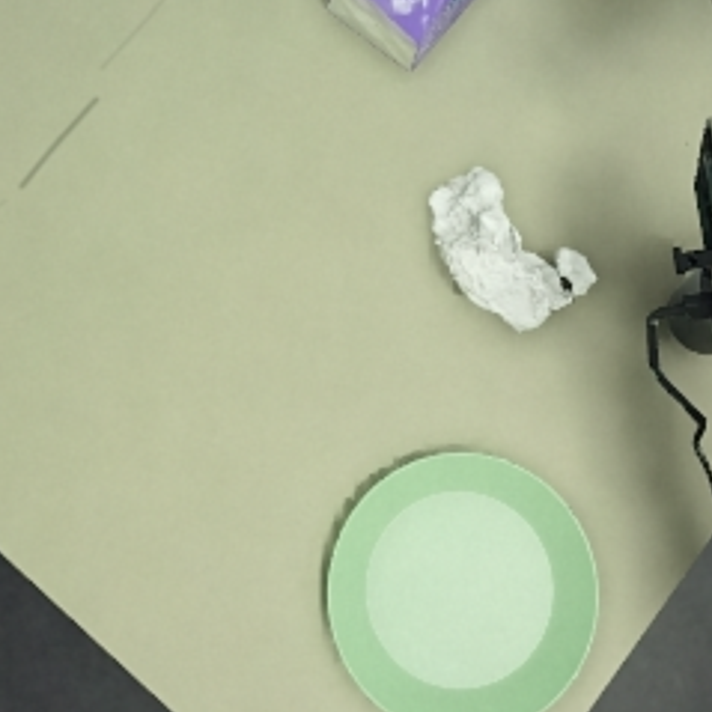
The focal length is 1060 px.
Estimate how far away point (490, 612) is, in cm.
74.7
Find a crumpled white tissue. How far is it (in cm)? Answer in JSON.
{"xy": [463, 224], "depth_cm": 79.5}
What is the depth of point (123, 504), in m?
0.758
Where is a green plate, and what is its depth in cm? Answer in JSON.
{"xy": [433, 582], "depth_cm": 75.1}
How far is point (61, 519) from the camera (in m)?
0.753
